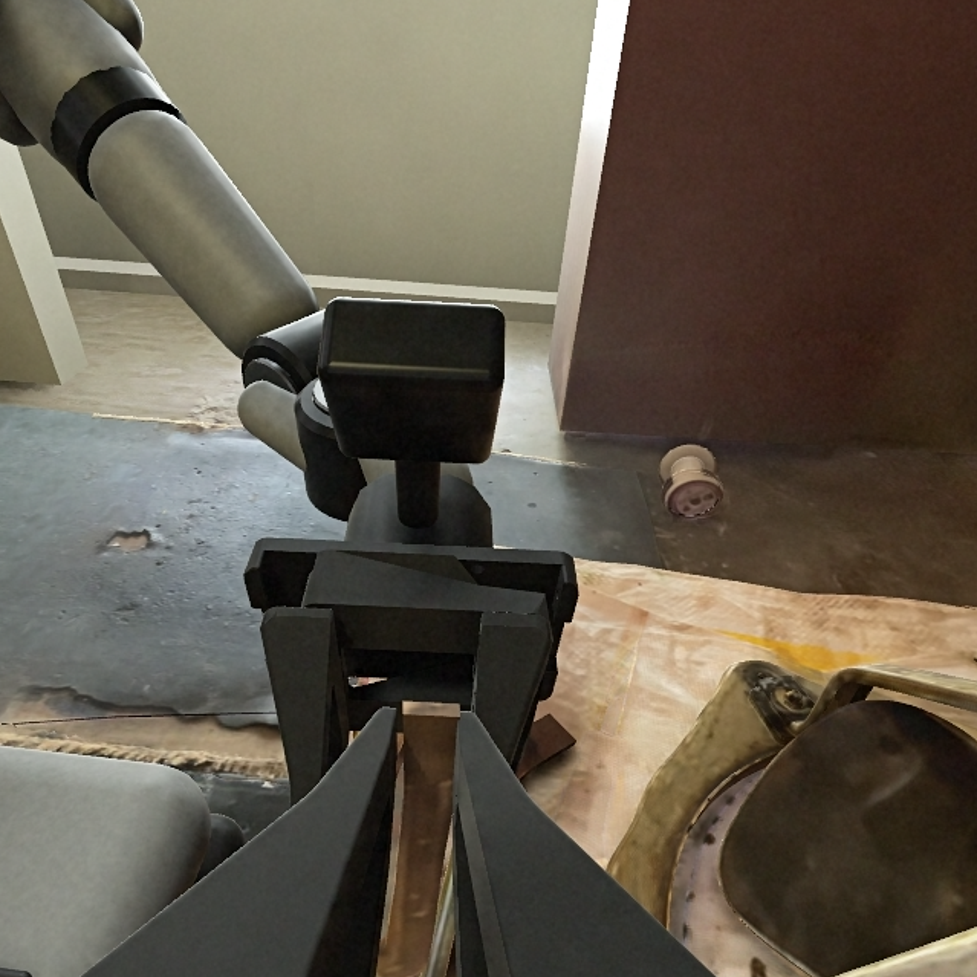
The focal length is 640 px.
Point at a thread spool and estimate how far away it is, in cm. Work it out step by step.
Location: (696, 497)
Edge pixels: (688, 445), (694, 517)
Size in the image = sqrt((694 - 688)^2 + (517 - 445)^2) = 72 px
Real size ≈ 11.5 cm
Depth = focal length * real size / size in the image = 640 * 11.5 / 72 = 102.2 cm
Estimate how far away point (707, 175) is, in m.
0.946
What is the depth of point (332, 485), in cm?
27.5
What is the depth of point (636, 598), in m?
0.405
